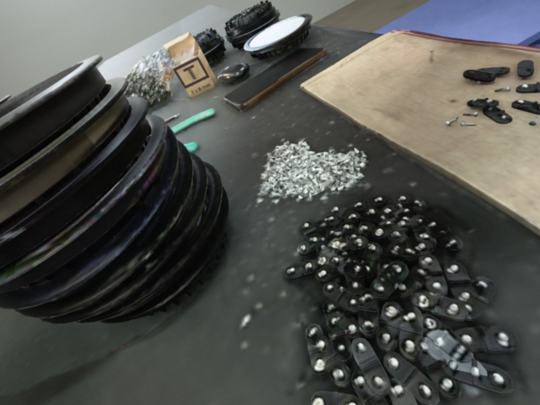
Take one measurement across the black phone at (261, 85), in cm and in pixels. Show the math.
True size ~ 16.9 cm
Endpoints: (230, 106), (320, 48)
Size in the image = sqrt((320 - 230)**2 + (106 - 48)**2) = 107 px
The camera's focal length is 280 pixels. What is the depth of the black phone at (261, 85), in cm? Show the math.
Distance = focal length * true size / size in the image = 280 * 16.9 / 107 = 44.2 cm
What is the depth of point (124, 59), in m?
1.765
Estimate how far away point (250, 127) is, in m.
0.365
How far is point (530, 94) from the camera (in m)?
0.210
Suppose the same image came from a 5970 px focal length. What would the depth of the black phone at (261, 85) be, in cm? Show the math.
Distance = focal length * true size / size in the image = 5970 * 16.9 / 107 = 942.9 cm
